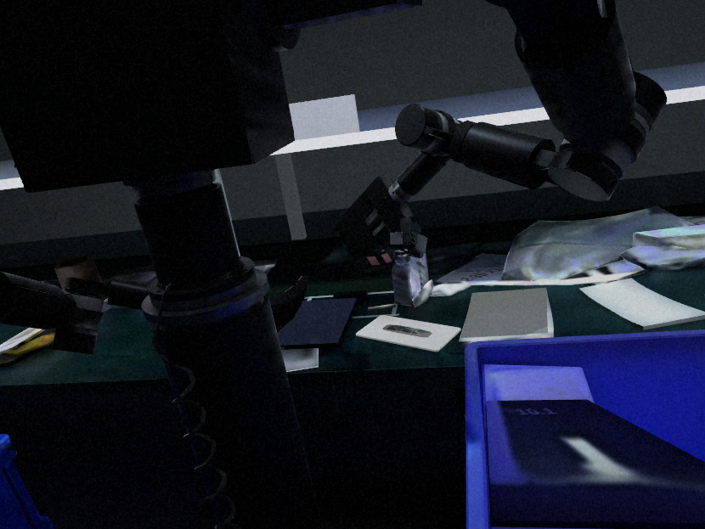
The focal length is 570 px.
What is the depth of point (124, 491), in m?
2.025
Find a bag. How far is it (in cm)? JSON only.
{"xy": [640, 256], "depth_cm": 129.5}
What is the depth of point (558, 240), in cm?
137.7
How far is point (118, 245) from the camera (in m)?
2.244
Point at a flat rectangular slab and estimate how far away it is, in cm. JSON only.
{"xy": [497, 318], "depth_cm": 112.4}
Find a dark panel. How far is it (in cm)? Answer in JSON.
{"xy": [561, 453], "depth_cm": 54.6}
